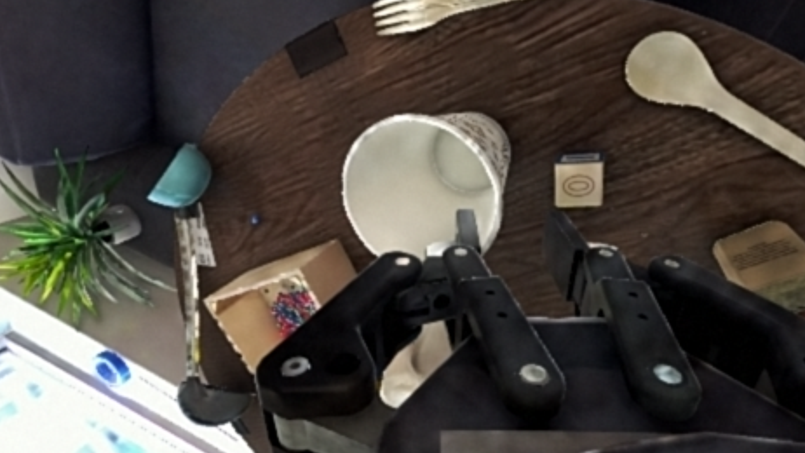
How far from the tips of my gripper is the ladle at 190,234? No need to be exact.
That's about 39 cm.

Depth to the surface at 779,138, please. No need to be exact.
About 24 cm.

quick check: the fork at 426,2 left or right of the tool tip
For the fork at 426,2, it's left.

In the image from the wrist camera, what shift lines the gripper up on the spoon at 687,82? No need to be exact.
Roughly 12 cm to the right and 5 cm up.

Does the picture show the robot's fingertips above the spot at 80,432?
Yes.

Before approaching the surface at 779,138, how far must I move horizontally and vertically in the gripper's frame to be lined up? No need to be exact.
To center the surface at 779,138 on the tool axis, the gripper moves 17 cm to the right and 2 cm up.

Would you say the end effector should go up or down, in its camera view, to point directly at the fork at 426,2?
It has to go up to point at the fork at 426,2.

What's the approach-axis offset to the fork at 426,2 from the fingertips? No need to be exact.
Approx. 15 cm.

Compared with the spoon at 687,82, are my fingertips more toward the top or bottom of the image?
The fingertips are closer to the bottom edge than the spoon at 687,82.

